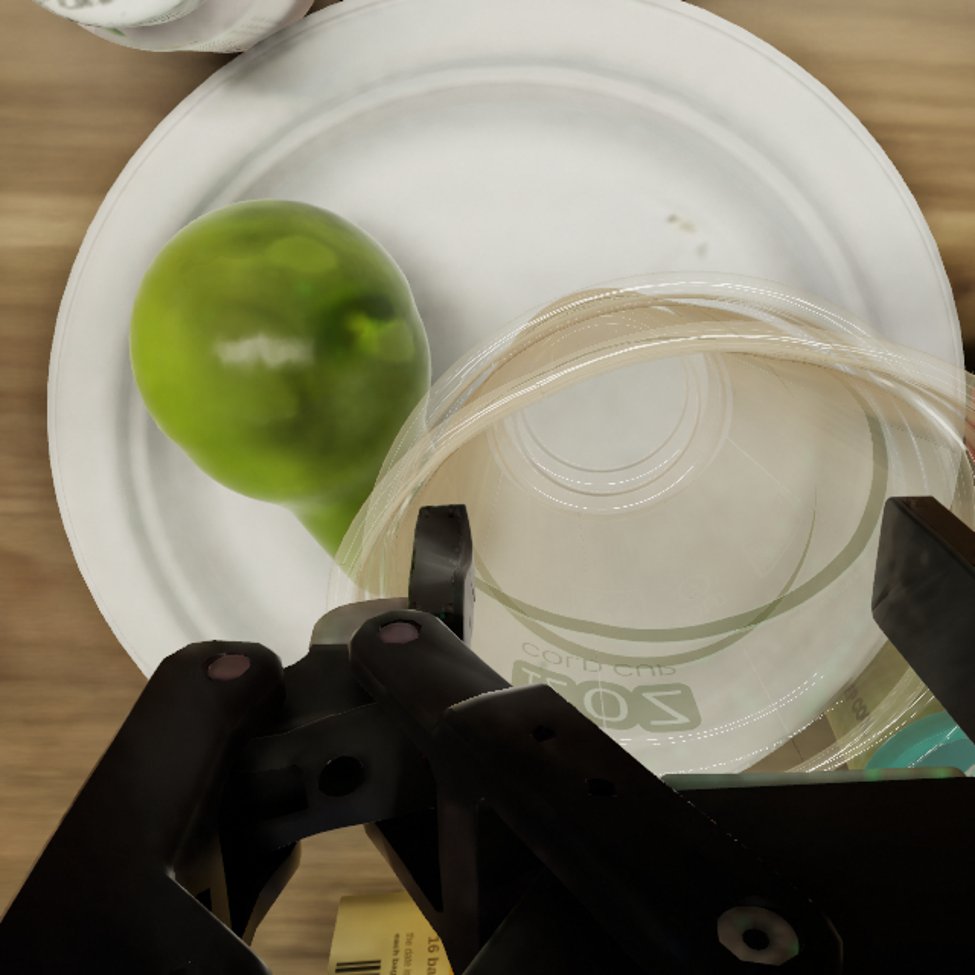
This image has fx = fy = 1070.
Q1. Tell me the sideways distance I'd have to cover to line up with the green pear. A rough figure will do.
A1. Left: 6 cm

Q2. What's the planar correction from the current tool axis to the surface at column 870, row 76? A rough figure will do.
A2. Right: 6 cm, up: 7 cm

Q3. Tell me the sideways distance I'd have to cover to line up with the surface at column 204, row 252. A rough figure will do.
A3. Left: 8 cm

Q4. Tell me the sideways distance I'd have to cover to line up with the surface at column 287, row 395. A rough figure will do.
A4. Left: 7 cm

